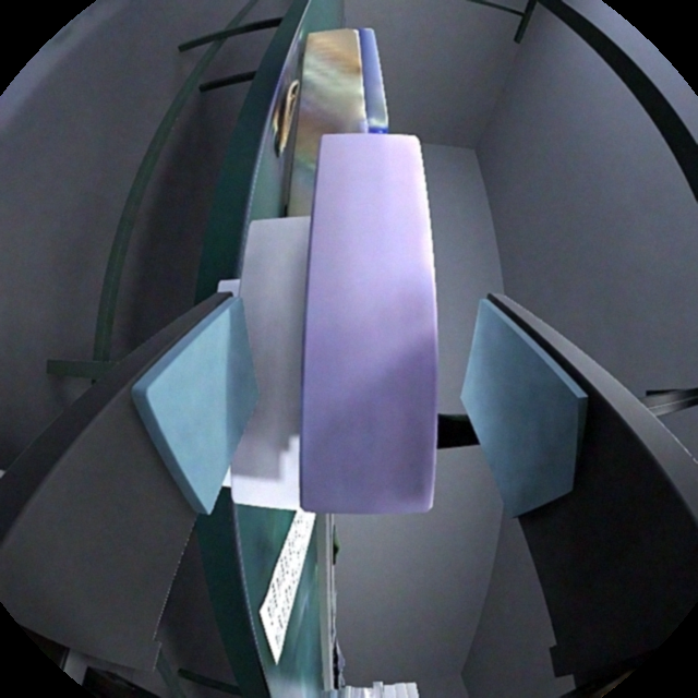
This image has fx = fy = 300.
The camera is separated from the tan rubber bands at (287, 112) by 0.210 meters.
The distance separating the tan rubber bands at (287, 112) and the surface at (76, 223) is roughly 0.819 meters.
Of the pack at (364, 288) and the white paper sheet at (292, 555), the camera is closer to the pack.
